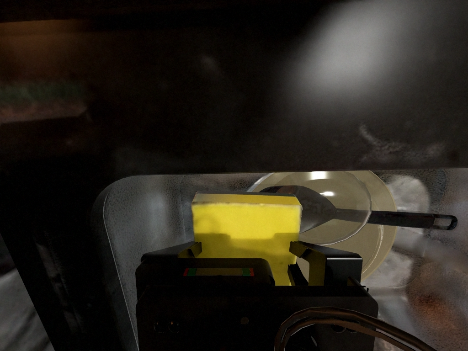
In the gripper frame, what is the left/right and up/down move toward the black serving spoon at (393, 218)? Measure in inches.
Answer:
Right 7.5 in / up 0.2 in
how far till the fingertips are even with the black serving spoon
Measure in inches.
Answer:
2.4 in
